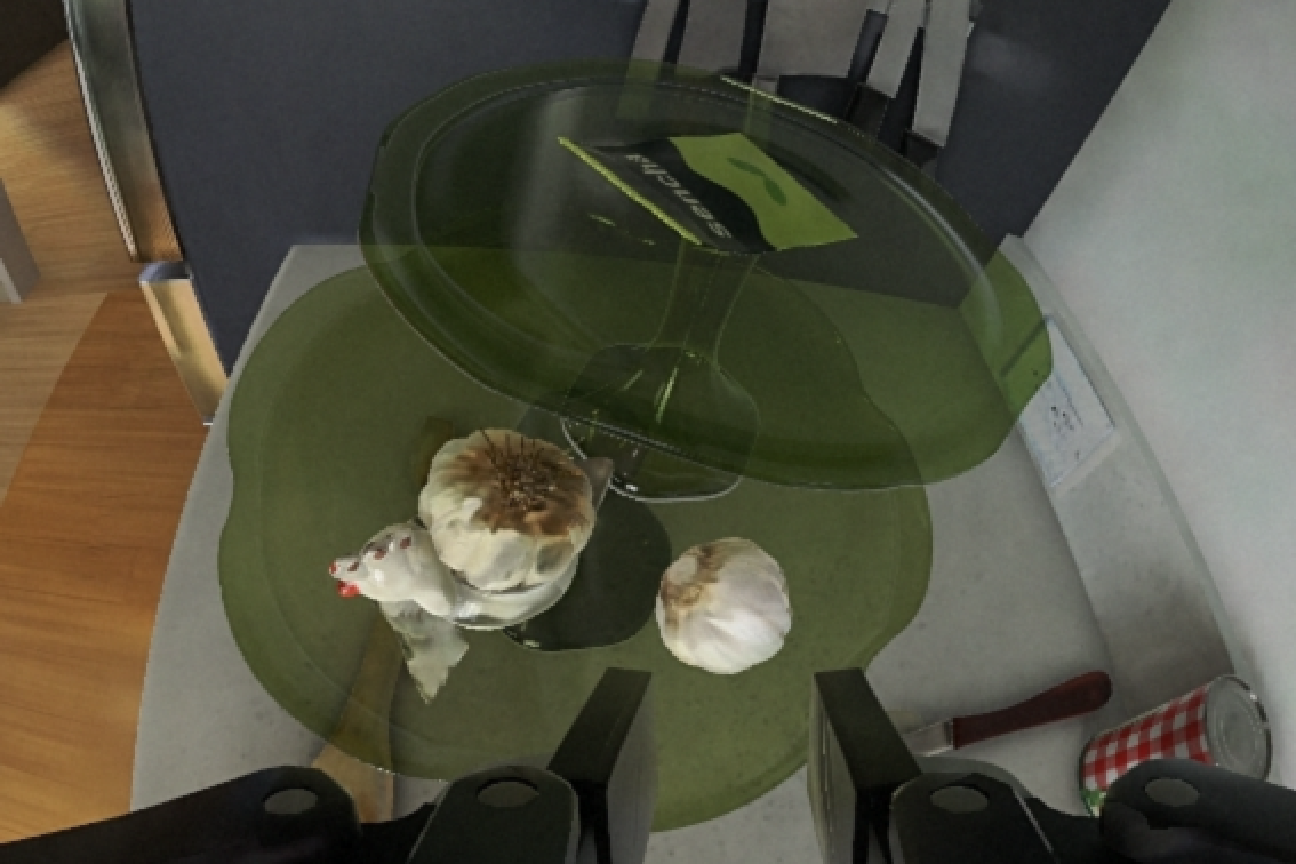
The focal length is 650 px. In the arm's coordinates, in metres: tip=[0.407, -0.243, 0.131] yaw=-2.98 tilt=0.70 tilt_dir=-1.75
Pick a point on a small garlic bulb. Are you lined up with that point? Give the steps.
Small garlic bulb: pixel (748, 611)
Going straight down, the gripper lands at: (631, 804)
Offset right in the image: about 0.027 m
Offset up in the image: about 0.056 m
Image right, in the arm's axes = (cos(yaw), sin(yaw)) = (cos(-2.98), sin(-2.98)) = (-0.987, -0.161)
Image up, in the arm's axes = (-sin(yaw), cos(yaw)) = (0.161, -0.987)
Move = offset right * image right + offset up * image up = 0.027 * (-0.987, -0.161) + 0.056 * (0.161, -0.987) = (-0.018, -0.060) m
Goal = tip + move = (0.407, -0.243) + (-0.018, -0.060) = (0.389, -0.303) m
Length of the move = sqrt((-0.018)^2 + (-0.060)^2) = 0.063 m
Lined up (within 0.02 m)? 0.063 >= 0.02, so no
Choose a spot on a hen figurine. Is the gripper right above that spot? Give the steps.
Hen figurine: pixel (410, 549)
Going straight down, the gripper lands at: (631, 804)
Offset right in the image: about -0.072 m
Offset up in the image: about 0.053 m
Image right, in the arm's axes = (cos(yaw), sin(yaw)) = (cos(-2.98), sin(-2.98)) = (-0.987, -0.161)
Image up, in the arm's axes = (-sin(yaw), cos(yaw)) = (0.161, -0.987)
Move = offset right * image right + offset up * image up = -0.072 * (-0.987, -0.161) + 0.053 * (0.161, -0.987) = (0.080, -0.041) m
Goal = tip + move = (0.407, -0.243) + (0.080, -0.041) = (0.487, -0.284) m
Length of the move = sqrt(0.080^2 + (-0.041)^2) = 0.090 m
Lined up (within 0.02 m)? 0.090 >= 0.02, so no
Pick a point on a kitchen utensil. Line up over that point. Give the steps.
Kitchen utensil: pixel (965, 732)
Going straight down, the gripper lands at: (631, 804)
Offset right in the image: about 0.206 m
Offset up in the image: about 0.054 m
Image right, in the arm's axes = (cos(yaw), sin(yaw)) = (cos(-2.98), sin(-2.98)) = (-0.987, -0.161)
Image up, in the arm's axes = (-sin(yaw), cos(yaw)) = (0.161, -0.987)
Move = offset right * image right + offset up * image up = 0.206 * (-0.987, -0.161) + 0.054 * (0.161, -0.987) = (-0.195, -0.086) m
Goal = tip + move = (0.407, -0.243) + (-0.195, -0.086) = (0.212, -0.329) m
Length of the move = sqrt((-0.195)^2 + (-0.086)^2) = 0.213 m
Already lined up (within 0.02 m)? 0.213 >= 0.02, so no
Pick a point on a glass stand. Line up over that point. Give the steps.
Glass stand: pixel (792, 341)
Going straight down, the gripper lands at: (631, 804)
Offset right in the image: about 0.015 m
Offset up in the image: about 0.091 m
Image right, in the arm's axes = (cos(yaw), sin(yaw)) = (cos(-2.98), sin(-2.98)) = (-0.987, -0.161)
Image up, in the arm's axes = (-sin(yaw), cos(yaw)) = (0.161, -0.987)
Move = offset right * image right + offset up * image up = 0.015 * (-0.987, -0.161) + 0.091 * (0.161, -0.987) = (0.000, -0.092) m
Goal = tip + move = (0.407, -0.243) + (0.000, -0.092) = (0.407, -0.335) m
Length of the move = sqrt(0.000^2 + (-0.092)^2) = 0.092 m
Already lined up (within 0.02 m)? 0.092 >= 0.02, so no
